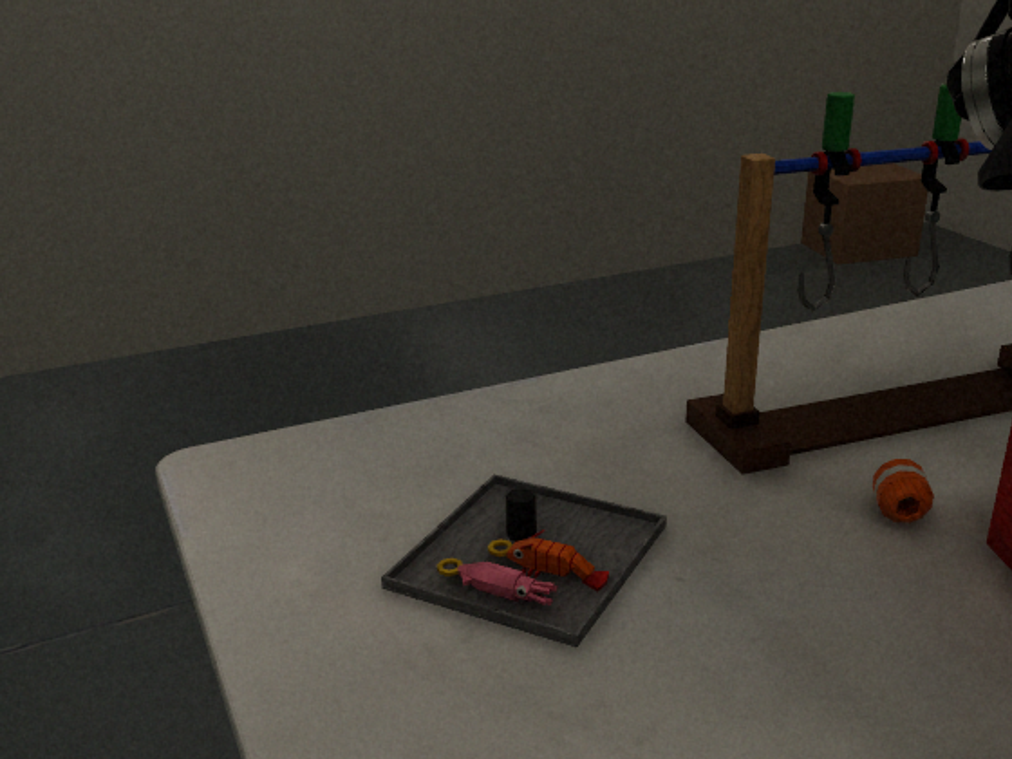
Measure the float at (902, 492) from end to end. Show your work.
True size ≈ 4.0 cm
Endpoints: (889, 461), (914, 520)
Size in pixels = √((914 - 889)² + (520 - 461)²) = 64 px
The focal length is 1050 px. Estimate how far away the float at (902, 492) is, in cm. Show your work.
Depth = focal length · true size / size in pixels = 1050 · 4.0 / 64 = 65.6 cm
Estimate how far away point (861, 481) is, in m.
0.696
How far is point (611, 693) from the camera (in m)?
0.513
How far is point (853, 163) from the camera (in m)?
0.672
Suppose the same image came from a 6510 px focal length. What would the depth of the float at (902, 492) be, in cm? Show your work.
Depth = focal length · true size / size in pixels = 6510 · 4.0 / 64 = 406.9 cm
